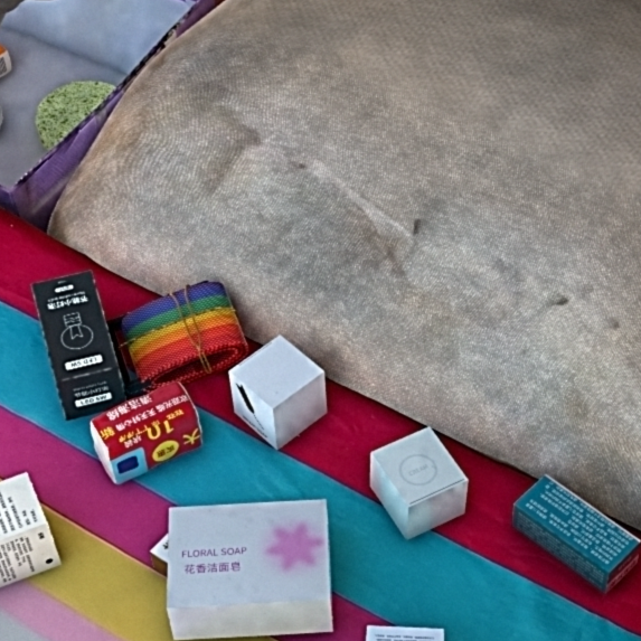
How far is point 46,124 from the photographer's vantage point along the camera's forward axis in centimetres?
133.0

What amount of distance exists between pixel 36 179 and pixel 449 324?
331 mm

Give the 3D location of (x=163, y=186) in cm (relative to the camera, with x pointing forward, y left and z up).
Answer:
(109.4, 10.1, 8.6)

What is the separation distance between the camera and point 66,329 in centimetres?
101.9

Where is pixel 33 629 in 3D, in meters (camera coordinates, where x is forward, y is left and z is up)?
(0.925, 0.161, -0.173)

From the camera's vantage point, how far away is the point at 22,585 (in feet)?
3.10

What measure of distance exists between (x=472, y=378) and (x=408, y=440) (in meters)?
0.07

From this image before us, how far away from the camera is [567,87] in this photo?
3.615 feet

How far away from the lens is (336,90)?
3.609 feet

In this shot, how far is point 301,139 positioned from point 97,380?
210 mm

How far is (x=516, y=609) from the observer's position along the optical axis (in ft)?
3.01

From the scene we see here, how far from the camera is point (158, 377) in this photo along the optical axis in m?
1.02

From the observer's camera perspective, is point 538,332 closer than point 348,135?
Yes

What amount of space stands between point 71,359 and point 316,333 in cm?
15.1

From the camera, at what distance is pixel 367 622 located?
91.8 cm
